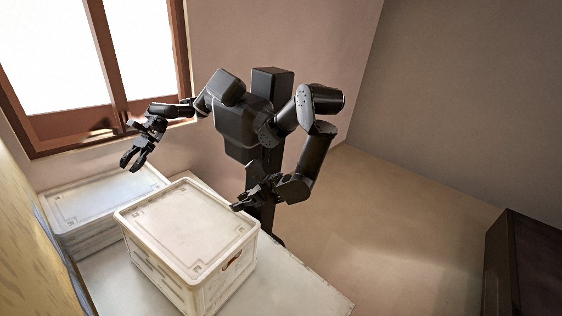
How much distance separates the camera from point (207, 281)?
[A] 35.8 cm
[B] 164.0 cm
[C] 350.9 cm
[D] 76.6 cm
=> [D] 76.6 cm
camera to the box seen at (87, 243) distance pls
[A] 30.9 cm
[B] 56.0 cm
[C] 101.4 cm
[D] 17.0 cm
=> [C] 101.4 cm
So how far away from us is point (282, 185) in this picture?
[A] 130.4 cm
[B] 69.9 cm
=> [B] 69.9 cm
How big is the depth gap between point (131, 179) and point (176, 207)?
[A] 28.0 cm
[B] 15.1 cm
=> [A] 28.0 cm
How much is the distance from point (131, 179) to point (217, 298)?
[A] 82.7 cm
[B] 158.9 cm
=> [A] 82.7 cm
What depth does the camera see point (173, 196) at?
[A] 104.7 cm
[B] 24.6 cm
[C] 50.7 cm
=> [A] 104.7 cm
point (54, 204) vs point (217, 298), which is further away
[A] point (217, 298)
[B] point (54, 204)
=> [B] point (54, 204)
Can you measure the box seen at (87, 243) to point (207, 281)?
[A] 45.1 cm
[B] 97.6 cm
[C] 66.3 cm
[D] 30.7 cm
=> [C] 66.3 cm
